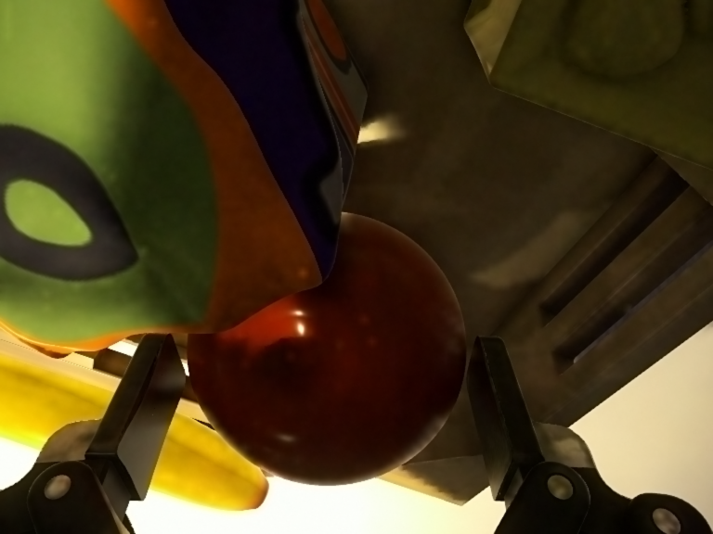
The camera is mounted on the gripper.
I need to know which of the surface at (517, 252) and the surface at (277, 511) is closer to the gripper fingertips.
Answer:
The surface at (517, 252).
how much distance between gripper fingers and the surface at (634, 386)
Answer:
143 mm.
